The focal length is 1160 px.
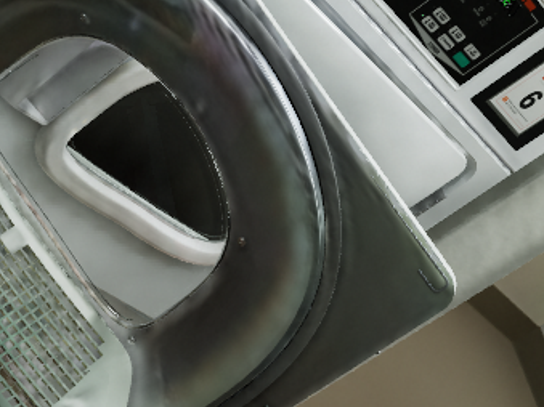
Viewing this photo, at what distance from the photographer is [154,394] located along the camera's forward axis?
117.0 centimetres

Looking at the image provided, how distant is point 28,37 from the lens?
3.743 ft

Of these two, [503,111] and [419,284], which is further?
[503,111]

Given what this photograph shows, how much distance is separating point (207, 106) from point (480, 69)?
1.391ft

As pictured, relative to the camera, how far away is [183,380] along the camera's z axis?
115.7cm

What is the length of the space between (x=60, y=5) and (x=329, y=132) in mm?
292

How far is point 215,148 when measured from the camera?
1.111m

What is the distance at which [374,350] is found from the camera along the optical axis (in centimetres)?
109.8

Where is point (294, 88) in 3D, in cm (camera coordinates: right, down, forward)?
(2.1, -10.5, 106.2)

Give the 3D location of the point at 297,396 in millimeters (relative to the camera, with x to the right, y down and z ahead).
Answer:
(25, 189, 1127)

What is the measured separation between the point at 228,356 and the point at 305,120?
24.8 cm

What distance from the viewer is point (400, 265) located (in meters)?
1.075

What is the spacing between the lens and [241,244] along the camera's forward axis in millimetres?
1118

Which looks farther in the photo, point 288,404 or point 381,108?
point 381,108

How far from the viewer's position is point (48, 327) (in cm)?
119.2

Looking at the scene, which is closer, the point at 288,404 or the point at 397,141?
the point at 288,404

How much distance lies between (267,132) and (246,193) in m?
0.067

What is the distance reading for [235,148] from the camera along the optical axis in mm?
1105

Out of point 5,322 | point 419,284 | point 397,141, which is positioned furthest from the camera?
point 397,141

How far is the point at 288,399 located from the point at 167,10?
1.289 ft

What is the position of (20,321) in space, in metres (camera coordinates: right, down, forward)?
(-0.259, 0.121, 1.191)

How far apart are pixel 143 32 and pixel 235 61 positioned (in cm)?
10.2

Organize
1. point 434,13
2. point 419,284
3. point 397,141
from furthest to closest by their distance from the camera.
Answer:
point 397,141 → point 434,13 → point 419,284
